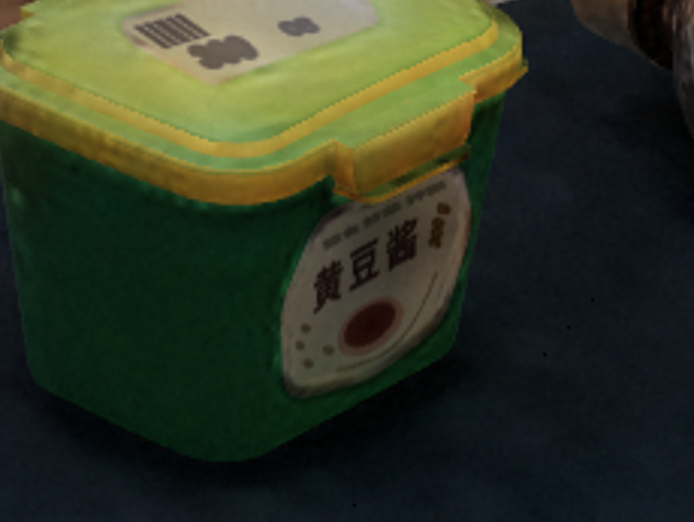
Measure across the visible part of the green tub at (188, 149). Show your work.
True size ≈ 9.3 cm
Edges: (9, 242), (494, 145)
Size in pixels = sqrt((494 - 9)^2 + (242 - 145)^2) = 495 px
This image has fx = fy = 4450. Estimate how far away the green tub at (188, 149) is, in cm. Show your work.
Depth = focal length * true size / size in pixels = 4450 * 9.3 / 495 = 83.6 cm
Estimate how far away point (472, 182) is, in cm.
84.5
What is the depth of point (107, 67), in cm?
81.6
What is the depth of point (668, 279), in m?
0.90
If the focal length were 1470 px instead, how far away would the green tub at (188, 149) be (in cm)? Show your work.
Depth = focal length * true size / size in pixels = 1470 * 9.3 / 495 = 27.6 cm
